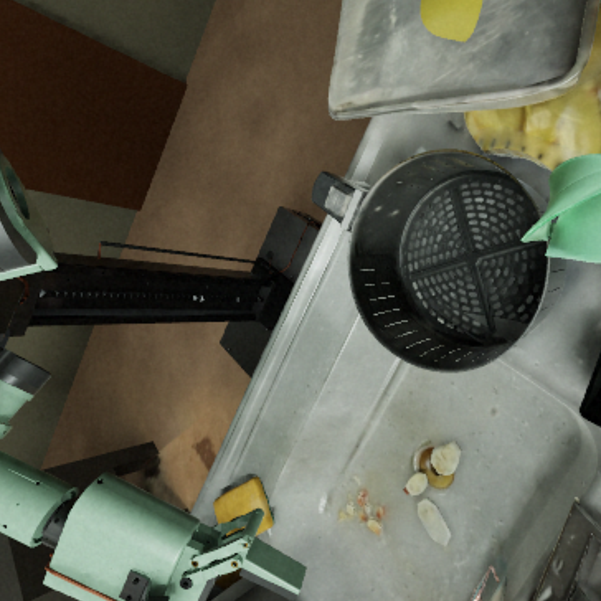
From where the camera stands, is point [345, 548] or the black air fryer basket located at [385, 246] closer?
black air fryer basket located at [385, 246]

How far do you reckon point [265, 306] is from point [550, 4]? Measure in cm.
110.0

For my depth test, please say which of point [230, 347] and point [238, 534] is the farther object.
point [230, 347]

Next, the distance between the black air fryer basket located at [385, 246] and point [238, 534]. Measure in cm.
32.9

Not the pixel distance, the real one: how far is point [482, 464] from point [215, 598]? Measure in cm.
38.6

From this vantage point, how far off is point [215, 598]? Measure in cm.
61.2

